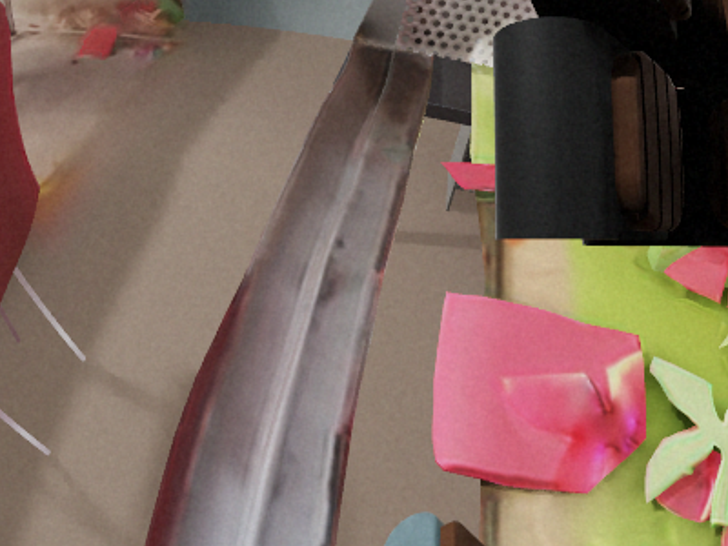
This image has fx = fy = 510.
- Kindly provide the distance between pixel (x=688, y=193) and the folded red paper located at (x=495, y=403). Round it. Answer in a sentence.
- As the crow flies, pixel (x=688, y=193) to the folded red paper located at (x=495, y=403) is 17 cm.
- I'd like the distance from the camera to the folded red paper located at (x=495, y=403). Round it. Answer in a sentence.
- From the viewpoint of this photo, the folded red paper located at (x=495, y=403) is 21 cm away.
- What's the distance to pixel (x=688, y=193) from the camera position? Round it. Answer in a sentence.
- In camera coordinates, pixel (x=688, y=193) has a depth of 5 cm.
- Pixel (x=641, y=124) is how far from the camera? Round it. Answer in a sentence.
- Judging by eye, pixel (x=641, y=124) is 4 cm from the camera.
- the depth at pixel (x=488, y=435)? Round it. Answer in a sentence.
- The z-distance from the camera to pixel (x=488, y=435) is 19 cm.
- Tell me which of pixel (x=707, y=293) and pixel (x=443, y=394) sits nearer to the lens. Answer in a sentence.
- Checking pixel (x=707, y=293) against pixel (x=443, y=394), the one with less depth is pixel (x=443, y=394).
